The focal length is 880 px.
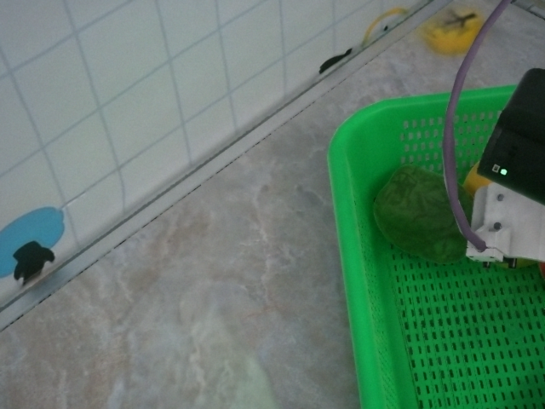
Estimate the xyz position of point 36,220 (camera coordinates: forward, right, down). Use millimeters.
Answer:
(785, -211, 14)

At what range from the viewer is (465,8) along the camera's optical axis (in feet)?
3.216

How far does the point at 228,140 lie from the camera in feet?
3.002

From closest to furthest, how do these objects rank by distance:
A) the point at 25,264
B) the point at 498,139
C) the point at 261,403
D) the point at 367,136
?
the point at 498,139, the point at 261,403, the point at 367,136, the point at 25,264

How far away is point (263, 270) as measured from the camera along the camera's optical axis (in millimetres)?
774

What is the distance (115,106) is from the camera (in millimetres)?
779

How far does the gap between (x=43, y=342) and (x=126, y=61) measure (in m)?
0.250

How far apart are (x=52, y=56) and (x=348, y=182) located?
0.257m

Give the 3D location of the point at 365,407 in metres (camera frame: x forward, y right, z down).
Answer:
(0.571, 0.060, 0.132)

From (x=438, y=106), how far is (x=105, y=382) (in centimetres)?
36.0

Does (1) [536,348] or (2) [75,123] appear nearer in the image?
(1) [536,348]

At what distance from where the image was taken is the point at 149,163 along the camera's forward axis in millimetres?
849

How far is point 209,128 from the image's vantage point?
88.4cm

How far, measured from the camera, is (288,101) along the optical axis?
95.1 cm

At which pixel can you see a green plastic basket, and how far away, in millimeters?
(371, 300), 653 millimeters

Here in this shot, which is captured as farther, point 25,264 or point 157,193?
point 157,193

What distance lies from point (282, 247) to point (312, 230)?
3.2 cm

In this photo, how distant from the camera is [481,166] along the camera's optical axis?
50.4cm
